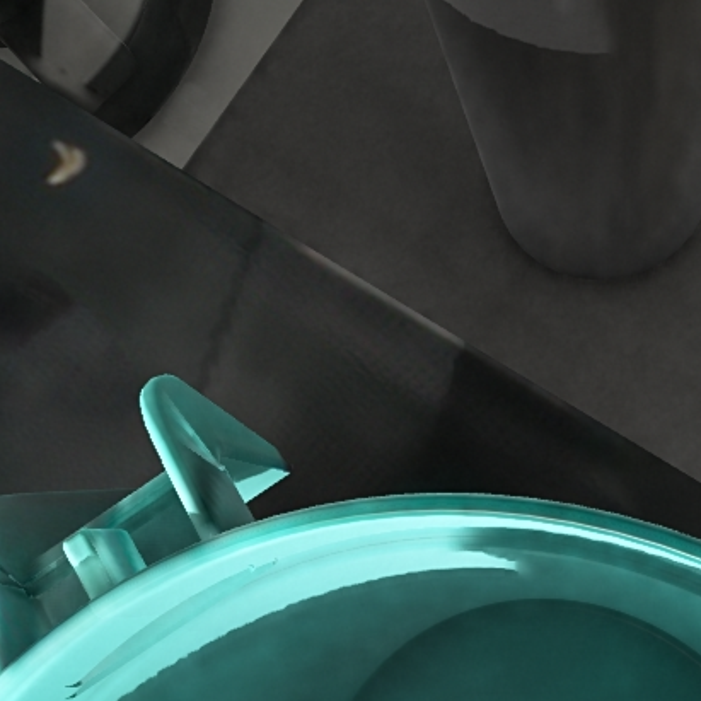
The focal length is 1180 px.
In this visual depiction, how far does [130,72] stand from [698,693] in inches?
34.95

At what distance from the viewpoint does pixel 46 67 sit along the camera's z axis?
1073 mm

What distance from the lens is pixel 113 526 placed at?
157mm

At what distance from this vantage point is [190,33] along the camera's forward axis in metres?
1.059

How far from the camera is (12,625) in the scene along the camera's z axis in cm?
15.0

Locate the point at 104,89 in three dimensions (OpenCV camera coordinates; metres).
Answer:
(-0.220, -0.234, 1.057)

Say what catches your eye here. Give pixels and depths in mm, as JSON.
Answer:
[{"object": "standing electric fan", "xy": [81, 55], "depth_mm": 1067}]

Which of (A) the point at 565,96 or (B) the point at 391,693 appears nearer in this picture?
(B) the point at 391,693

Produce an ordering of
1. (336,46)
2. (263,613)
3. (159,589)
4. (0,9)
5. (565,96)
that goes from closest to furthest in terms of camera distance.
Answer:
(159,589)
(263,613)
(565,96)
(336,46)
(0,9)

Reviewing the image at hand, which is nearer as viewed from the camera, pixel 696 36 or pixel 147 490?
pixel 147 490

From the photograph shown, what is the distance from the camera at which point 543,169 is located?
51.4cm

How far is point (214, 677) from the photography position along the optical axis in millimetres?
193

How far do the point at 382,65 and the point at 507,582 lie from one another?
579 millimetres

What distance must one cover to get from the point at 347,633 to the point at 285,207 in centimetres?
54.6

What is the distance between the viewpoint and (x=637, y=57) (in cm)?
38.7

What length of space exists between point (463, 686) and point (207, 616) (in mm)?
151

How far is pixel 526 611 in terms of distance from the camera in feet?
0.964

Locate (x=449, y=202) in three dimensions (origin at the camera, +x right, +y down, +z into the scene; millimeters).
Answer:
(62, -93, 735)
